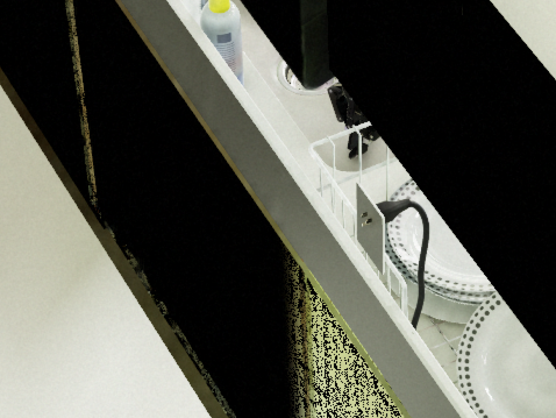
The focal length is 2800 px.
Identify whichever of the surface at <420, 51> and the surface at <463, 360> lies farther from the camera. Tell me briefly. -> the surface at <463, 360>
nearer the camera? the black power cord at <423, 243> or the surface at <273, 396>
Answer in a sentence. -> The black power cord at <423, 243> is closer.
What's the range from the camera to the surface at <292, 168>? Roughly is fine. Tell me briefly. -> About 401 cm.
